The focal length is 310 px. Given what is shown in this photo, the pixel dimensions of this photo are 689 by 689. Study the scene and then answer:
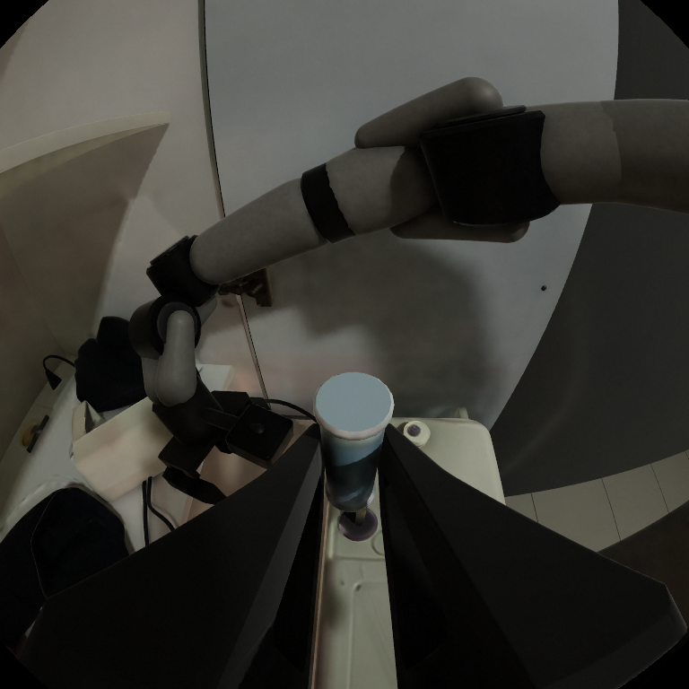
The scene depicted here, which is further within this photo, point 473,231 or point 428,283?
point 428,283

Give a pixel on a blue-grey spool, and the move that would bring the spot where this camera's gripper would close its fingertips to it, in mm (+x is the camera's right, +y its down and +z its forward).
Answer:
(356, 396), offset (1, -17, -22)

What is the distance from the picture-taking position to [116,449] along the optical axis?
0.999 ft

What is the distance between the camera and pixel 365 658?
0.089 metres

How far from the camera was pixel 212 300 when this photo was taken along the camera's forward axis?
291 millimetres

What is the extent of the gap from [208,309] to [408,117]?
24.2cm

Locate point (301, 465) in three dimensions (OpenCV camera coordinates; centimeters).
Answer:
(-0.8, 2.2, 5.3)

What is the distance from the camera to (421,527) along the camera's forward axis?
0.039 meters

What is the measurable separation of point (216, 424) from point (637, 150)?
1.150 ft

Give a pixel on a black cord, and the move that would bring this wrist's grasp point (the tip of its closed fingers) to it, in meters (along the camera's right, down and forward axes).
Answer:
[145,496], offset (-0.261, 0.171, 0.232)

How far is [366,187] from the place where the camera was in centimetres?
19.0

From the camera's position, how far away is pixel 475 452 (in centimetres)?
17.3

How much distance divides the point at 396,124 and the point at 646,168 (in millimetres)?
156

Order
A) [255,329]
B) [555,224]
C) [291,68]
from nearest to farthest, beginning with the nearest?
[291,68] → [555,224] → [255,329]

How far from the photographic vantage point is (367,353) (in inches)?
18.10

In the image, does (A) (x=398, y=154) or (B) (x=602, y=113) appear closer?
(B) (x=602, y=113)

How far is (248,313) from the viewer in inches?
16.60

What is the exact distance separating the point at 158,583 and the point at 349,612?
0.447 ft

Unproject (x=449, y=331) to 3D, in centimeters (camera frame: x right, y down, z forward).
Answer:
(14.8, -1.8, 42.3)
